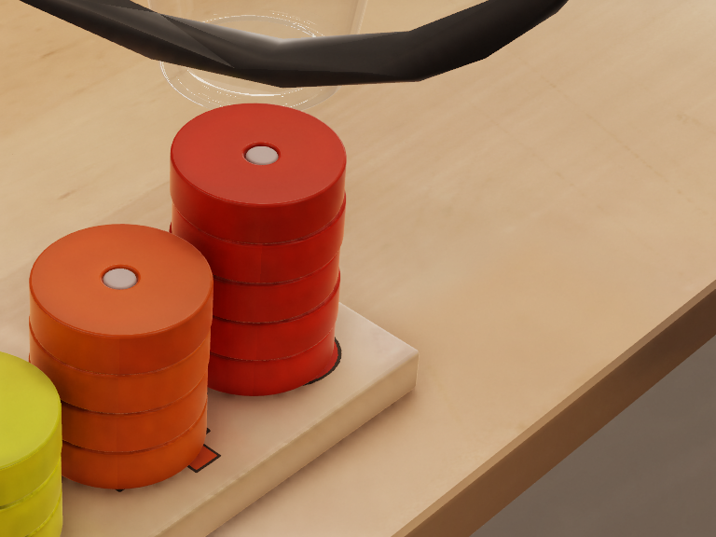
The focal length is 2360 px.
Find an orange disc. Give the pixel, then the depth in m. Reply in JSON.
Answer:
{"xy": [141, 315], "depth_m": 0.465}

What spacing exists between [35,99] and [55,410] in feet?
0.574

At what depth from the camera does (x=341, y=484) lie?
508 mm

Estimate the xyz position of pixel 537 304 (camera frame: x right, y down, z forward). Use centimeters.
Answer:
(4.3, 0.9, 56.1)

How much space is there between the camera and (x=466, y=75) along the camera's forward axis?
25.02 inches

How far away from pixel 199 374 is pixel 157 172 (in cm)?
12.3

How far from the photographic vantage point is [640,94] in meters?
0.634

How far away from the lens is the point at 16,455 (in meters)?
0.447

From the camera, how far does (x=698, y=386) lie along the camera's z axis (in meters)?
0.592

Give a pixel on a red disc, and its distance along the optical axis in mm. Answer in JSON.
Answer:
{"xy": [203, 163], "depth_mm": 489}

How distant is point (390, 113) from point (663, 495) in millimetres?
122

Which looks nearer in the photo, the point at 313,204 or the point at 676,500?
the point at 313,204

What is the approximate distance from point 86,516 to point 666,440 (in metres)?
0.174

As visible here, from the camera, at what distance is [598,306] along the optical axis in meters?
0.562

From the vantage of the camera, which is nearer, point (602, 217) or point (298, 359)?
point (298, 359)

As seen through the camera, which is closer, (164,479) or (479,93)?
(164,479)

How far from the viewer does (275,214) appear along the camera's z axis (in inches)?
18.92

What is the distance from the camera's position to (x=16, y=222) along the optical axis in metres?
0.573

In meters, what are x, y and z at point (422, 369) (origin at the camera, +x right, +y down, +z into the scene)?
(0.015, 0.023, 0.540)
